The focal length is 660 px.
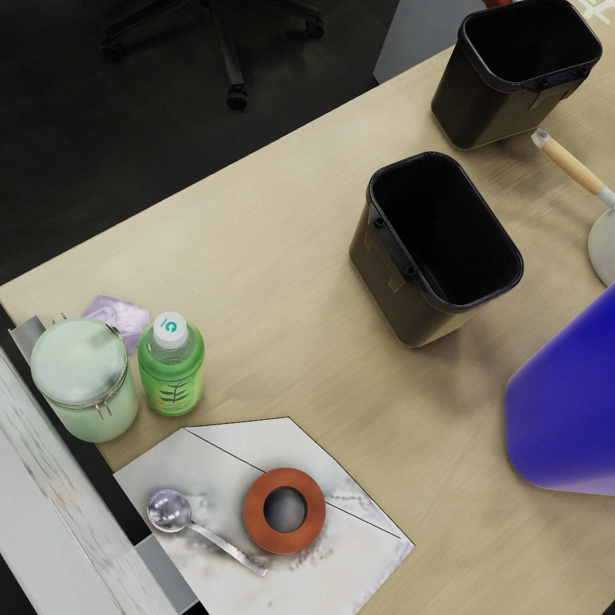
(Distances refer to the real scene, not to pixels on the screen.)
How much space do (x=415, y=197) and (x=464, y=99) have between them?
0.179 metres

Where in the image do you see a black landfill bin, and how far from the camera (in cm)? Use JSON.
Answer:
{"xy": [442, 276], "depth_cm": 88.8}

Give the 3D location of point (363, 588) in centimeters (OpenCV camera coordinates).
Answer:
(6.1, 31.1, 72.8)

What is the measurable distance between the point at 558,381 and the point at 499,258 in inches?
6.31

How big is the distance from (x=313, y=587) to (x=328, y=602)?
0.073ft

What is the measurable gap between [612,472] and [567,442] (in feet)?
0.158

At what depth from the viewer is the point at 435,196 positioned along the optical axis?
835 millimetres

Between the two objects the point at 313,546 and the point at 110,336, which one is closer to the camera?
the point at 110,336

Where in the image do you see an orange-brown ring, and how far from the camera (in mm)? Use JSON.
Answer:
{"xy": [307, 536], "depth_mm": 722}

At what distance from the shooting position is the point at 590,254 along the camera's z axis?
0.954 m

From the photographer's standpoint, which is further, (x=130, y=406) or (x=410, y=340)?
(x=410, y=340)

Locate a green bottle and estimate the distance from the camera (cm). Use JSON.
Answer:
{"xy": [167, 348], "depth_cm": 60.6}

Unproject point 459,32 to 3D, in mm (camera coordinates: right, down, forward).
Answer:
(202, -365, 873)

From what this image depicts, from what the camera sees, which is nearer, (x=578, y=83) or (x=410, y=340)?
(x=410, y=340)

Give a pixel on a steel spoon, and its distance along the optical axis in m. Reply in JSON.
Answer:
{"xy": [175, 513], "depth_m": 0.724}

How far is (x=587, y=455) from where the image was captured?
2.122ft

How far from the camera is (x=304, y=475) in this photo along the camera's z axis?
0.747 metres

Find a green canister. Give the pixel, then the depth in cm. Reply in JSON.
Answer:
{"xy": [71, 348], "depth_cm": 61.0}

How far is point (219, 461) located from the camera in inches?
29.75

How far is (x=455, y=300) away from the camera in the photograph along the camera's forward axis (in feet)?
2.890

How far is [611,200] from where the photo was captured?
91.8 centimetres

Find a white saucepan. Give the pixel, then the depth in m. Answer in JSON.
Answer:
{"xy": [606, 257], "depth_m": 0.919}

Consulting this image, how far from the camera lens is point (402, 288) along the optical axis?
766 millimetres
